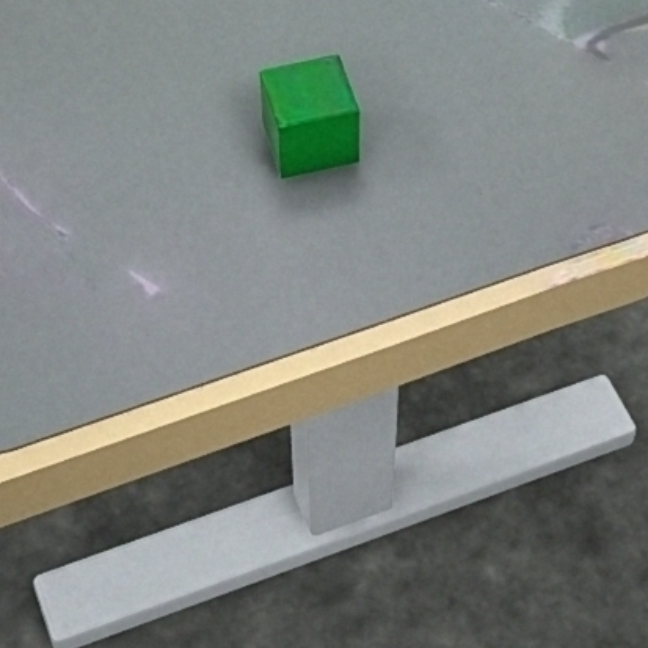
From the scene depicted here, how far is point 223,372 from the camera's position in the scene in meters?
0.83

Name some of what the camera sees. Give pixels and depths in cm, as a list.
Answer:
- green block (297, 101): 87.0 cm

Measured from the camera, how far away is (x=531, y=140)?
0.91 meters

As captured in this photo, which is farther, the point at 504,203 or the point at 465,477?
the point at 465,477

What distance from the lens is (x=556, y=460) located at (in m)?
1.65

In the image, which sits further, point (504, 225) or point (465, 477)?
point (465, 477)

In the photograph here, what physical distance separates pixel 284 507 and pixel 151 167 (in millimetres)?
767

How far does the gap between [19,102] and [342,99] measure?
17.6 centimetres

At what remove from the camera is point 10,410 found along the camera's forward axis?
32.34 inches

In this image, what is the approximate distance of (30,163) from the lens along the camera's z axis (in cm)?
90.1

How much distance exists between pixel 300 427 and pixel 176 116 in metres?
0.60

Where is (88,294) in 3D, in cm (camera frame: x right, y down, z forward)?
(-11.3, -1.4, 85.7)

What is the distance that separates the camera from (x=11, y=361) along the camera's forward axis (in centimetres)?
83.6

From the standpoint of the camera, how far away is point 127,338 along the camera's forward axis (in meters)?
0.84

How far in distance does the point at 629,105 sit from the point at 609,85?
0.055ft

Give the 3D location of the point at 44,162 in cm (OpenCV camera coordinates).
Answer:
(-14.1, -8.2, 90.2)

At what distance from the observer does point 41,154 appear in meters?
0.90
